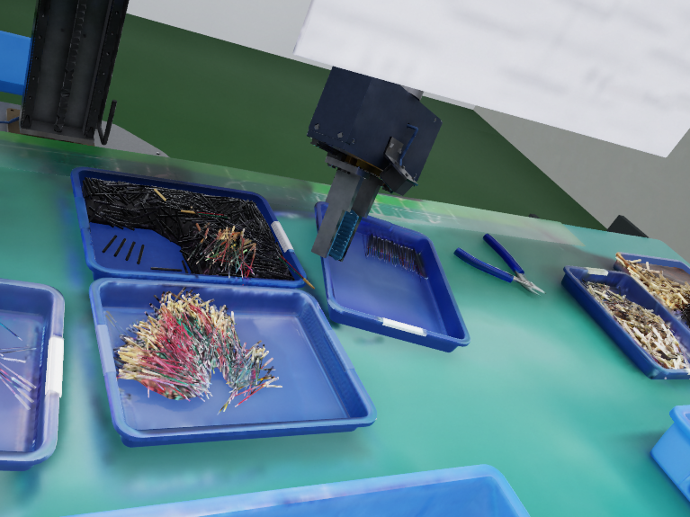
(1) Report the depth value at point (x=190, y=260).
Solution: roughly 60.9 cm
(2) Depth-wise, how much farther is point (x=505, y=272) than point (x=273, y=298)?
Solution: roughly 28.6 cm
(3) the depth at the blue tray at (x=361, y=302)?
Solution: roughly 68.9 cm
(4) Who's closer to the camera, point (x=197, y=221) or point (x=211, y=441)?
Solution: point (x=211, y=441)
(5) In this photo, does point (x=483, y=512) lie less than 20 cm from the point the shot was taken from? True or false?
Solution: false
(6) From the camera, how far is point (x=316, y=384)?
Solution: roughly 55.3 cm
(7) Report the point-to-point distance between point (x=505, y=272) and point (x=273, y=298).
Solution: roughly 41.0 cm
